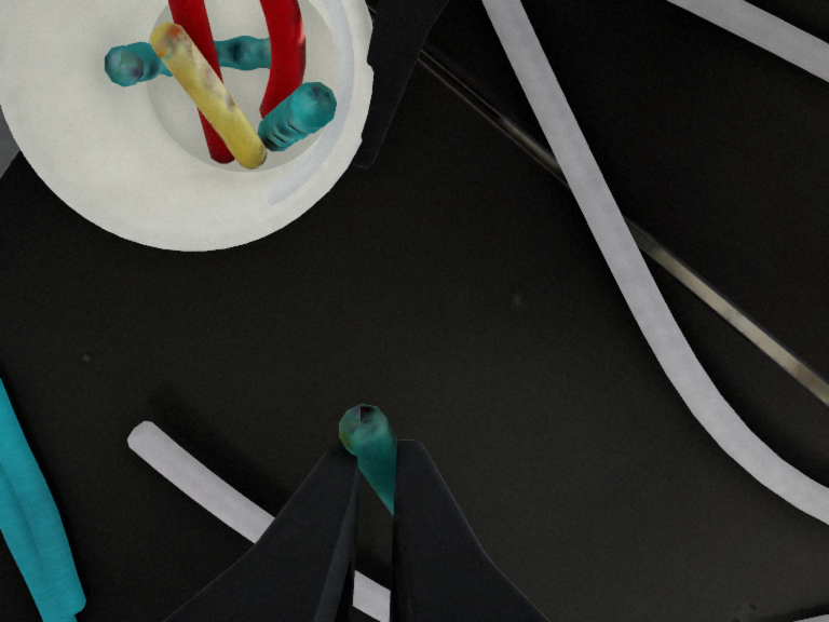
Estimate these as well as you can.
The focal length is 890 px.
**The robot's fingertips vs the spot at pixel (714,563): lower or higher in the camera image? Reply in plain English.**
The robot's fingertips are higher in the camera image.

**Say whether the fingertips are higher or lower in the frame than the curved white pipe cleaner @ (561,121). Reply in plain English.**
The fingertips are lower in the frame.

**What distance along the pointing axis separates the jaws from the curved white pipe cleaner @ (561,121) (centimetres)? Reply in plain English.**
Moving straight along its axis, the tool tip reaches the level of the curved white pipe cleaner @ (561,121) after 8.6cm.

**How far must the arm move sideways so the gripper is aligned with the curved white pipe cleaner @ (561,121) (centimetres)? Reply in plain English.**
With respect to the gripper tips, the lateral displacement of the curved white pipe cleaner @ (561,121) is 3.4cm to the right.

